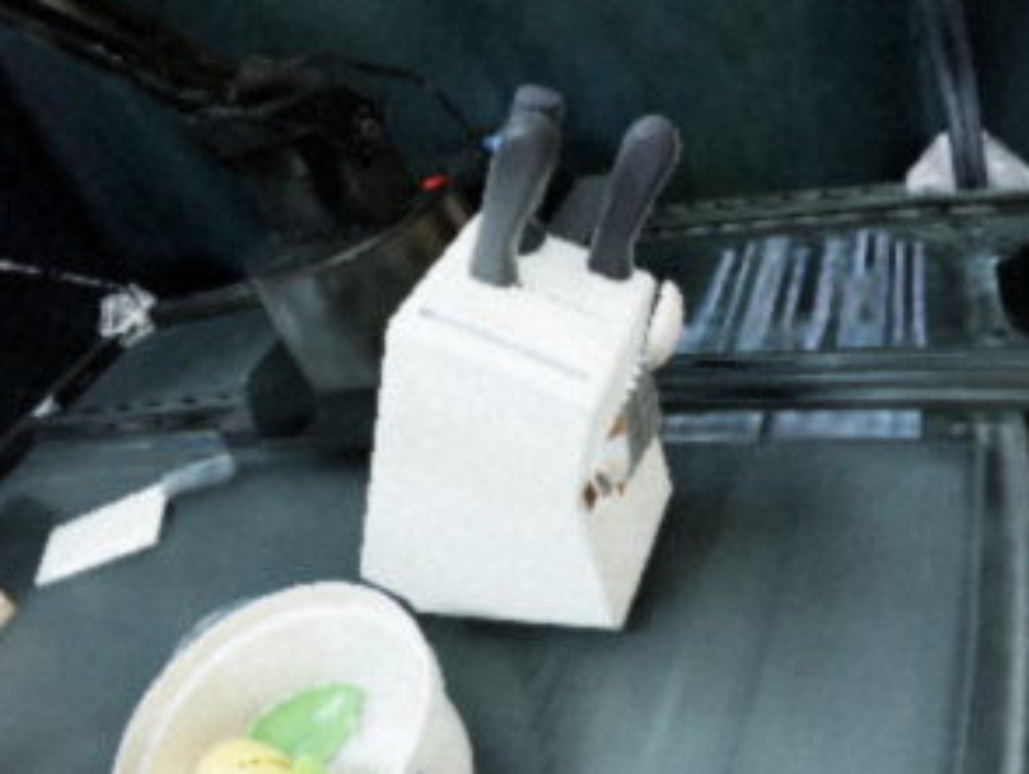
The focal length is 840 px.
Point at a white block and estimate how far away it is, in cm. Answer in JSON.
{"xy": [519, 432], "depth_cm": 24.4}
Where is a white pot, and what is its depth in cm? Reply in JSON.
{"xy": [418, 754], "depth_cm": 22.5}
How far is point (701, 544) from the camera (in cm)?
30.9
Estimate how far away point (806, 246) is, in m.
0.43
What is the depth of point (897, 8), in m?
0.35
